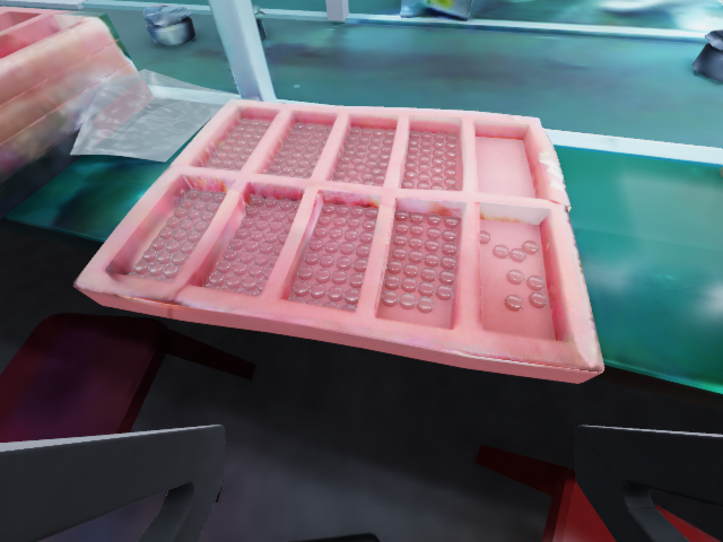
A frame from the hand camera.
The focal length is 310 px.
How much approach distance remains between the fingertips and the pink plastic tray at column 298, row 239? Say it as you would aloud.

two hundred three millimetres

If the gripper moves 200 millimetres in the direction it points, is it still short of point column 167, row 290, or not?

no

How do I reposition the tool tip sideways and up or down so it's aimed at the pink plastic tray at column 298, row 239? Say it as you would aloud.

sixty-eight millimetres left, eighty-four millimetres up

